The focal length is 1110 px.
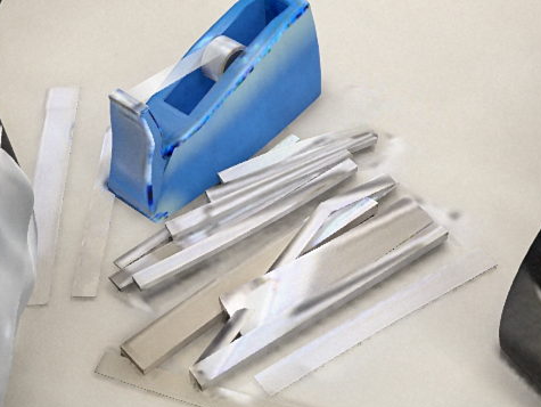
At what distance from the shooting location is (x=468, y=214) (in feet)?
3.00

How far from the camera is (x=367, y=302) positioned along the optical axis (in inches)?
33.75

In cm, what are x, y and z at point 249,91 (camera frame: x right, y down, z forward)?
(-1.7, -9.4, 93.9)

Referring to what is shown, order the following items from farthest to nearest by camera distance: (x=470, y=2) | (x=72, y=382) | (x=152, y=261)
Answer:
(x=470, y=2) > (x=152, y=261) > (x=72, y=382)

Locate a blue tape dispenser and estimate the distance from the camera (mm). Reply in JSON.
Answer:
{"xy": [186, 120], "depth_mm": 916}

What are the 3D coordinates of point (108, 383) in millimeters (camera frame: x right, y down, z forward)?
(-119, 132, 816)

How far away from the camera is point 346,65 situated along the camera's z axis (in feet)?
3.46

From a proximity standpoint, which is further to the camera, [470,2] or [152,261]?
[470,2]

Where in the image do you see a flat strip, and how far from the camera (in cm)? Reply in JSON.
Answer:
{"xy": [111, 361], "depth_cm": 82.7}

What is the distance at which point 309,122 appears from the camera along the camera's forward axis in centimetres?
100.1

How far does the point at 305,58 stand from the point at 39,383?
0.37 meters

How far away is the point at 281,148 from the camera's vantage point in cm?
96.7

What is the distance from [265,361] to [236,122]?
22.2cm

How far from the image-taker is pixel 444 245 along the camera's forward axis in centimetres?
89.4

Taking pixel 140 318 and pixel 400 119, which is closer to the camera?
pixel 140 318

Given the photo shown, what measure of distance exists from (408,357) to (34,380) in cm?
27.6

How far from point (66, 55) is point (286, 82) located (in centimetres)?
24.2

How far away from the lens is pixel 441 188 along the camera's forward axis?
937 mm

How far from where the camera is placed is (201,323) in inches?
32.97
